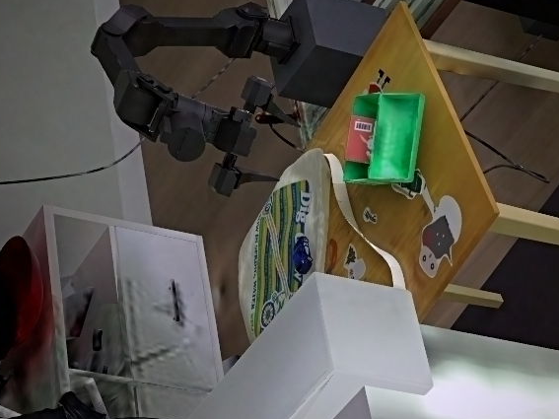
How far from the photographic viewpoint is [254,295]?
341.0 cm

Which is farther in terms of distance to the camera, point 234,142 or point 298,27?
point 298,27

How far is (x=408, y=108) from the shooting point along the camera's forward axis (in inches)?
119.55

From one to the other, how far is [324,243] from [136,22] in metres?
0.47

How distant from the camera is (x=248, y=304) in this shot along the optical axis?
3421 mm

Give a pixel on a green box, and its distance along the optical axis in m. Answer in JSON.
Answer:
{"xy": [385, 111], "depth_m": 3.046}

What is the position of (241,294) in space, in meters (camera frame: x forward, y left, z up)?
(3.454, 0.067, -0.148)

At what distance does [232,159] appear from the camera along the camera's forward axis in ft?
9.95

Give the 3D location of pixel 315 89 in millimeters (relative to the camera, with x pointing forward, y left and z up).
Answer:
(3483, -64, 213)

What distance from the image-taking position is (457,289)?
11.904ft

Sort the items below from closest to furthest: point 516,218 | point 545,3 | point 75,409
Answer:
point 516,218
point 75,409
point 545,3

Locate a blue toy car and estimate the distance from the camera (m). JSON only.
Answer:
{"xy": [302, 262], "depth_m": 3.238}

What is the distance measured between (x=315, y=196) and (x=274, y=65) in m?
0.34

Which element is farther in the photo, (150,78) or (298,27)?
(298,27)

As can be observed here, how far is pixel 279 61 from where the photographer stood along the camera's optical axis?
136.53 inches

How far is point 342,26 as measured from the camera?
346.0 centimetres

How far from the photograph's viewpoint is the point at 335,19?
3.46 m

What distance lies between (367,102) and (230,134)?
265 mm

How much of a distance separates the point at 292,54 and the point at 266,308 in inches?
17.80
